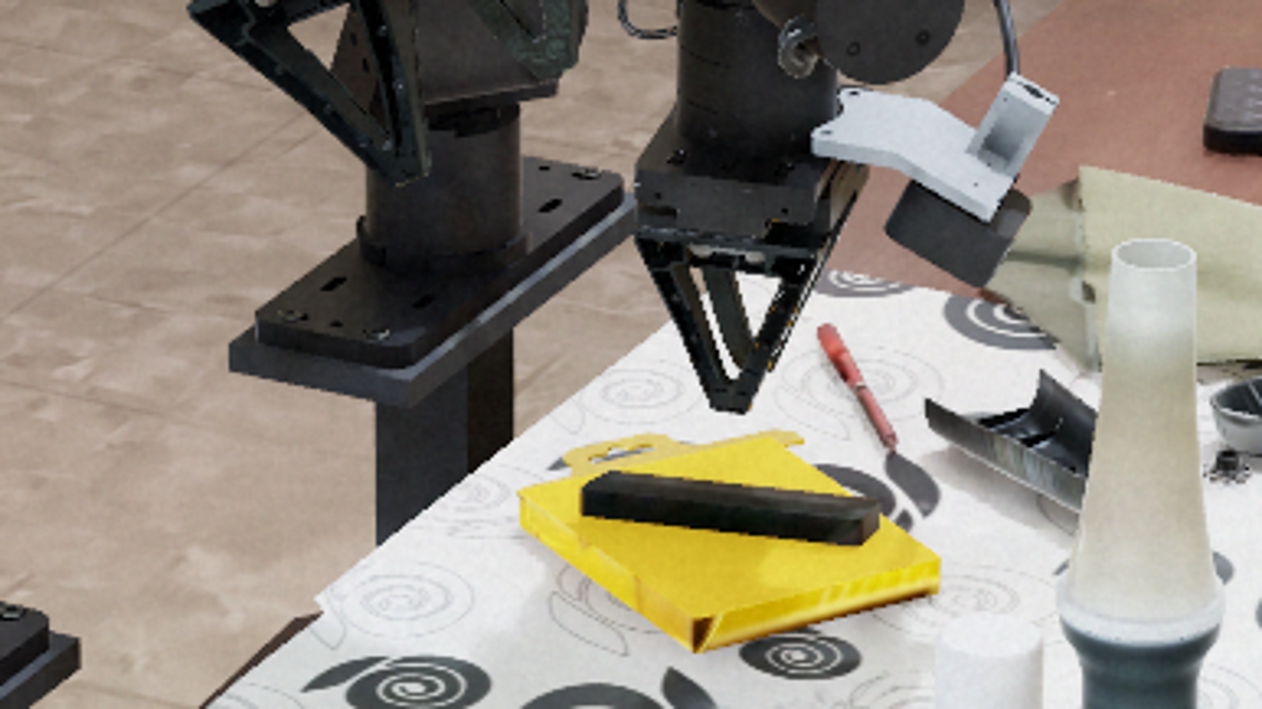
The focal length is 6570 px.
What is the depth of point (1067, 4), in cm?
290.8
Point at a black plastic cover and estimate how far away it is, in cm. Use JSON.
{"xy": [1008, 442], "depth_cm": 242.0}
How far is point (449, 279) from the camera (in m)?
2.592
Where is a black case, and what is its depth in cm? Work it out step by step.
Location: (635, 504)
Endpoints: (579, 491), (878, 524)
Apparent span = √((878 - 579)² + (524 - 491)²) = 301 px
Physical span ≈ 10.9 cm
Distance from the camera = focal length · physical span / apparent span = 6570 · 10.9 / 301 = 237.9 cm
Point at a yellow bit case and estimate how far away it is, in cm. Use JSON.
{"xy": [707, 589], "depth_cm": 232.5}
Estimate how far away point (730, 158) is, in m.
2.297
